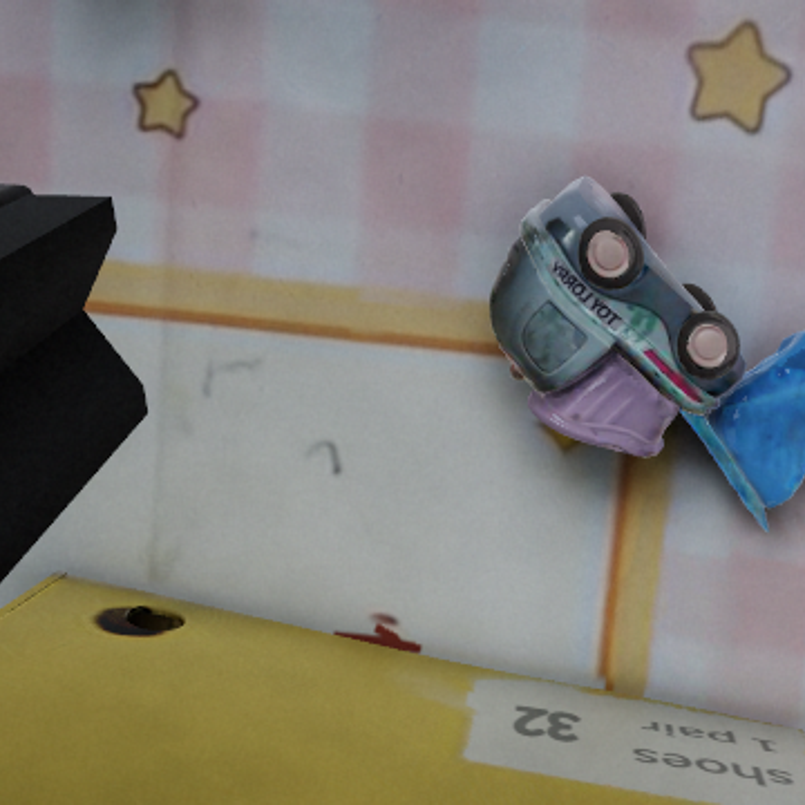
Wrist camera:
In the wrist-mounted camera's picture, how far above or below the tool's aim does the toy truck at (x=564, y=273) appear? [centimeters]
Shift 3.2 centimeters down to line up.
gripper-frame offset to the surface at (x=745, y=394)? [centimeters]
4.7 centimeters right, 6.5 centimeters down and 11.2 centimeters forward to get there.
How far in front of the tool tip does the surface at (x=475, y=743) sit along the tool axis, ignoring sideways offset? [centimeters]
Roughly 7.3 centimeters.
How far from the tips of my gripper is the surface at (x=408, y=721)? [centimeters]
Around 16.0 centimeters, I'd say.
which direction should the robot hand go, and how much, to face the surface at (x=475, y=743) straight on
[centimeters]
Shift 1.7 centimeters left and 13.8 centimeters down.
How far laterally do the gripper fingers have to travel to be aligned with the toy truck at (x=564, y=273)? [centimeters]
Looks like 0.3 centimeters right.
